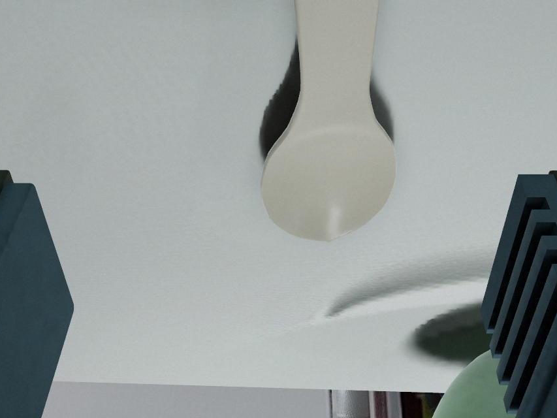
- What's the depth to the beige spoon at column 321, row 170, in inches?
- The depth is 7.3in.
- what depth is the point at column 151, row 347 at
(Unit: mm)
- Approximately 364mm.
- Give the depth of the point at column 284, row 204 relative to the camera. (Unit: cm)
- Somewhere near 19.0cm.
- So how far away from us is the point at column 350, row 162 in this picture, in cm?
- 18.2cm.
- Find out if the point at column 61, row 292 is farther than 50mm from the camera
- Yes
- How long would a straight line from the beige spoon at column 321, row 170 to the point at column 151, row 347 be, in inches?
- Around 8.3in.
